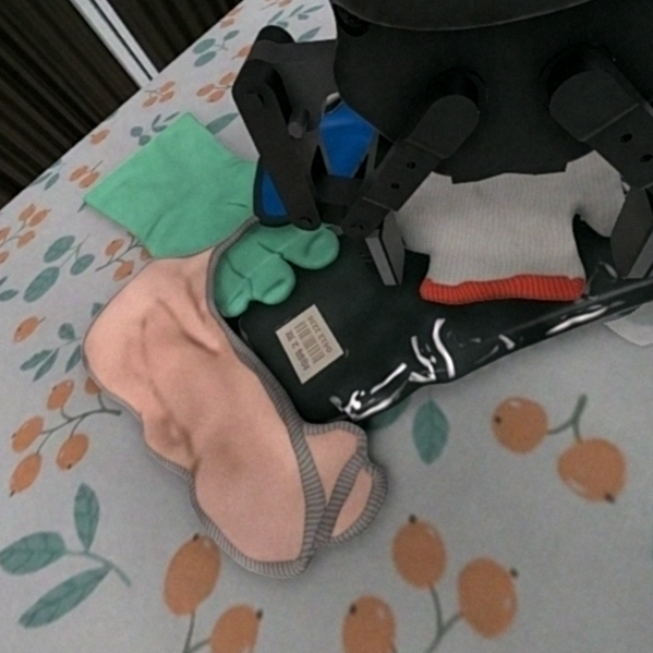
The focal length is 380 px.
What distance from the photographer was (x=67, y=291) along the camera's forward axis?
1.035ft

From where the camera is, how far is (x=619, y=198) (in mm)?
158

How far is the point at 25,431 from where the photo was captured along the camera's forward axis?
10.23 inches

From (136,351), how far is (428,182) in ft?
0.659

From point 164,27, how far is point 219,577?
40.55 inches

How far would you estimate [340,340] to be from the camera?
7.49 inches

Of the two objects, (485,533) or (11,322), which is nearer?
(485,533)

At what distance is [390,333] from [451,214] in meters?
0.067

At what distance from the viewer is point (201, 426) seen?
0.673 feet

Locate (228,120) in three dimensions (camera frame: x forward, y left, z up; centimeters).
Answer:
(35.6, 9.2, 19.9)

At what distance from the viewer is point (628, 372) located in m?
0.148

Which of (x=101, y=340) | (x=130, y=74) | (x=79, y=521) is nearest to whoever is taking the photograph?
(x=79, y=521)

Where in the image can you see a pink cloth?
(232, 428)

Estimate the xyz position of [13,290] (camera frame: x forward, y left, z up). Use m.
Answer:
(0.344, 0.263, 0.033)

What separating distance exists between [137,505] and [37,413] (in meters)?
0.111

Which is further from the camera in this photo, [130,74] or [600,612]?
[130,74]

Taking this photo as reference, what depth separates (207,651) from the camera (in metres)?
0.166

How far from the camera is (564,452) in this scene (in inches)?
5.75
